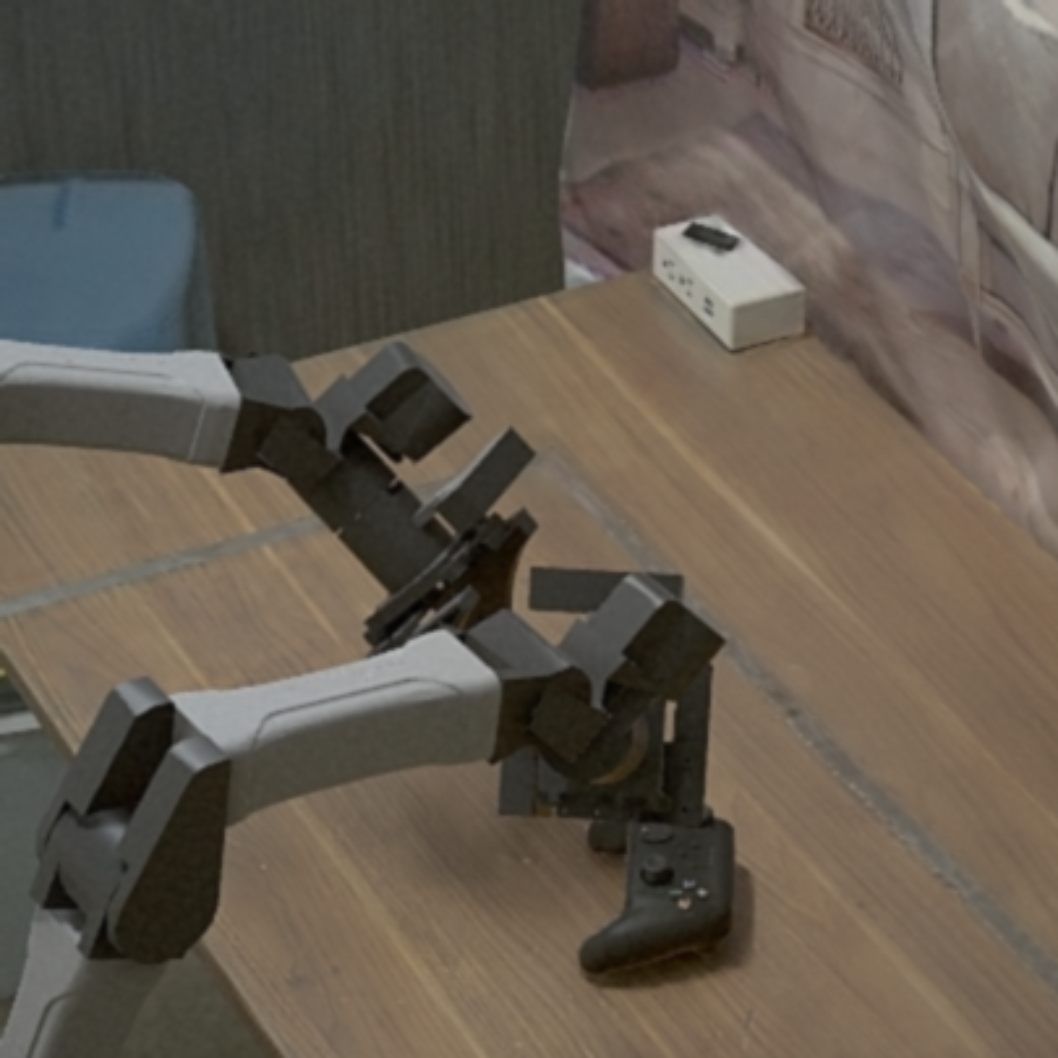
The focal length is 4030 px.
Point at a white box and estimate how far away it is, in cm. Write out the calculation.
Position in the image: (717, 278)
Edges: (695, 316), (759, 248)
Apparent size = sqrt((759 - 695)^2 + (316 - 248)^2) = 93 px
Actual size ≈ 7.9 cm
Depth = focal length * actual size / apparent size = 4030 * 7.9 / 93 = 342.3 cm
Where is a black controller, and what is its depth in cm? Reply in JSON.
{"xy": [664, 905], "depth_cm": 264.8}
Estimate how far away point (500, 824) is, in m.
2.78
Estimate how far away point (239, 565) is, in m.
3.03
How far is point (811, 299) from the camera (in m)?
3.28
